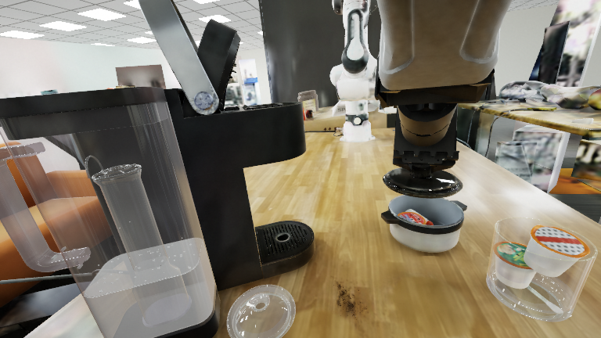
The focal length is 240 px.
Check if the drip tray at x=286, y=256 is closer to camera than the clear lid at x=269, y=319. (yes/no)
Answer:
no
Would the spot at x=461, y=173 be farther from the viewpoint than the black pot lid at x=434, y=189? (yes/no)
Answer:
yes
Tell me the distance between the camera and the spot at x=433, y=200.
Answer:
Approximately 491 millimeters.
